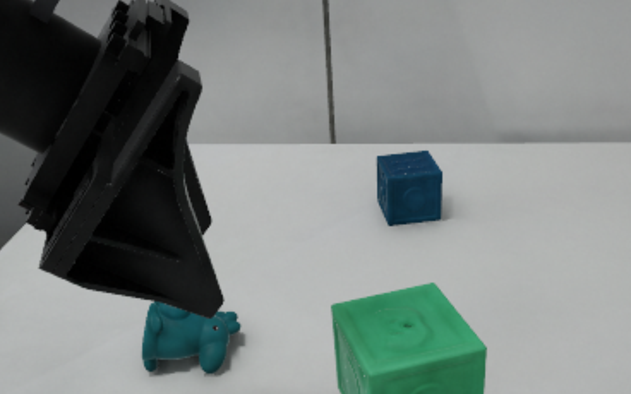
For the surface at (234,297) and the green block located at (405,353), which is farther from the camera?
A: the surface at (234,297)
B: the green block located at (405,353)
A
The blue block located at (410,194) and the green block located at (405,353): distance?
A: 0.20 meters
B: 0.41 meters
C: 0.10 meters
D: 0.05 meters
B
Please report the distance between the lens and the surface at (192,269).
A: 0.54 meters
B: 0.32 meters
B
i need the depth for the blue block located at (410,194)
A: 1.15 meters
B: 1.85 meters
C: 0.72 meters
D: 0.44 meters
C
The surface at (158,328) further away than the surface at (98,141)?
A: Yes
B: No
A
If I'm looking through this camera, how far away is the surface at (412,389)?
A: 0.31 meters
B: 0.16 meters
A
